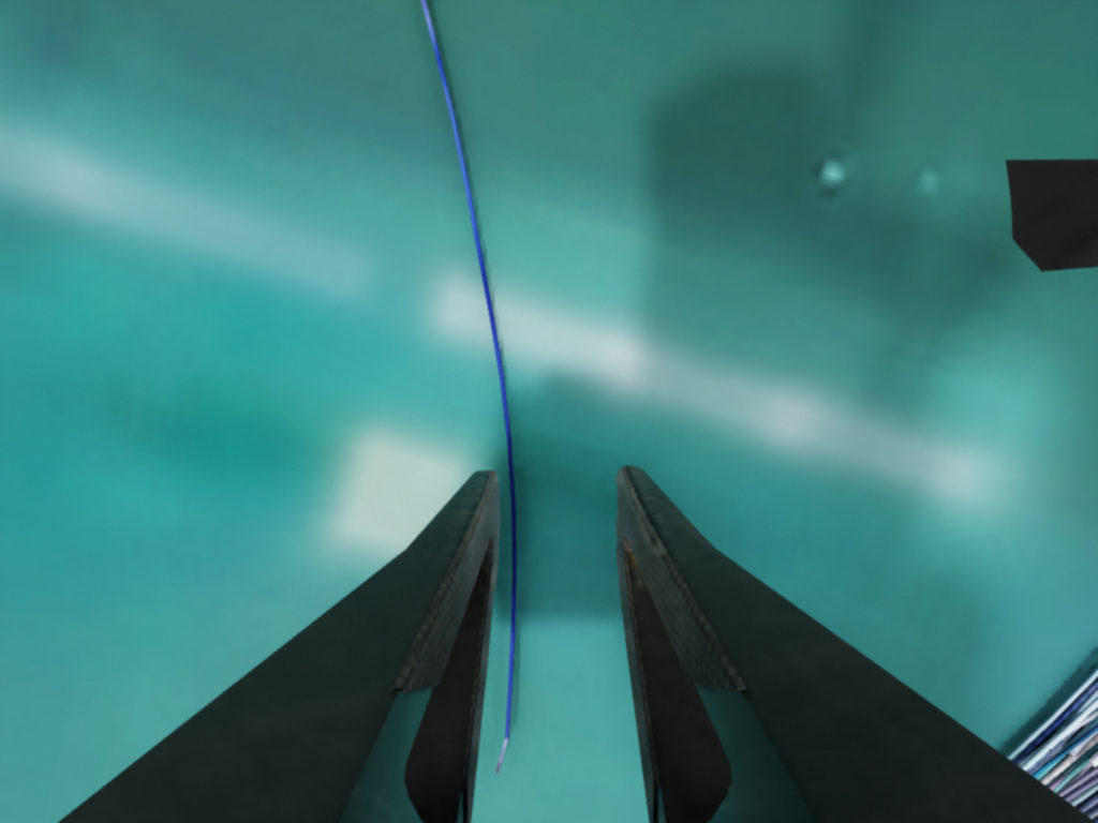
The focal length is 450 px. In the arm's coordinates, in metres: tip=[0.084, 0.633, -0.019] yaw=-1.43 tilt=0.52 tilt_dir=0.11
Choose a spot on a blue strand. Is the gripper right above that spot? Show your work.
Blue strand: pixel (429, 27)
Going straight down, the gripper lands at: (553, 460)
Error right in the image ≈ -0.033 m
Error up in the image ≈ 0.117 m
Image right, in the arm's axes = (cos(yaw), sin(yaw)) = (cos(-1.43), sin(-1.43)) = (0.140, -0.990)
Image up, in the arm's axes = (-sin(yaw), cos(yaw)) = (0.990, 0.140)
Move = error right × image right + error up × image up = -0.033 × (0.140, -0.990) + 0.117 × (0.990, 0.140) = (0.111, 0.049) m
Target = tip + move = (0.084, 0.633) + (0.111, 0.049) = (0.195, 0.682) m
Distance to move = √(0.111² + 0.049²) = 0.121 m
Lined up (within 0.02 m)? 0.121 ≥ 0.02, so no
